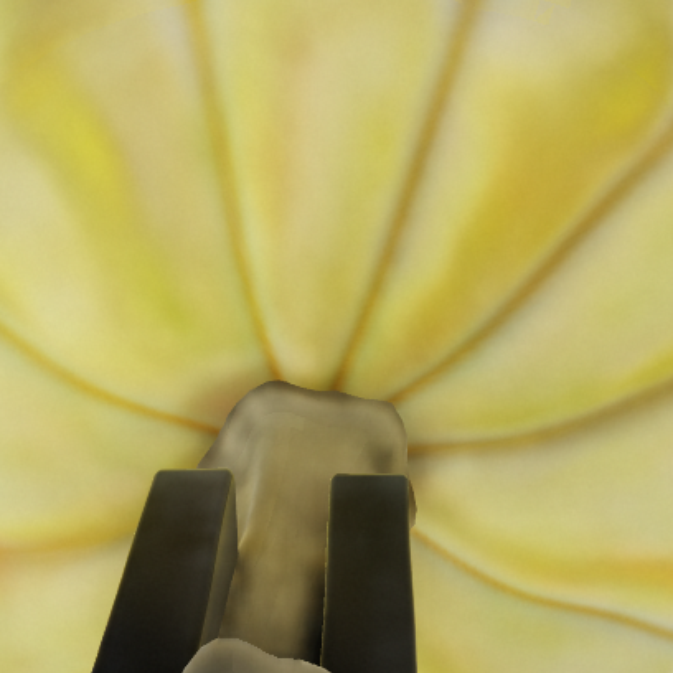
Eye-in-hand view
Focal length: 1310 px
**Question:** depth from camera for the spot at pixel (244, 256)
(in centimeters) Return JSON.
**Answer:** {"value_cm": 13.1}

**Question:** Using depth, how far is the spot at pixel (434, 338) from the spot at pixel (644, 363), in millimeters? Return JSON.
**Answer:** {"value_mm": 22}

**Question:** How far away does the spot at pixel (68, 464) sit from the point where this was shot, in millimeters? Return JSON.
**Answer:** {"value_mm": 141}

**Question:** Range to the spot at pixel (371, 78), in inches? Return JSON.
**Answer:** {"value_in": 4.9}

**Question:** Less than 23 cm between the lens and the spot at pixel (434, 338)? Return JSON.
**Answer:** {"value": true}

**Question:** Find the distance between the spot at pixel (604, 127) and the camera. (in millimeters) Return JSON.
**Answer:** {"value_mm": 126}

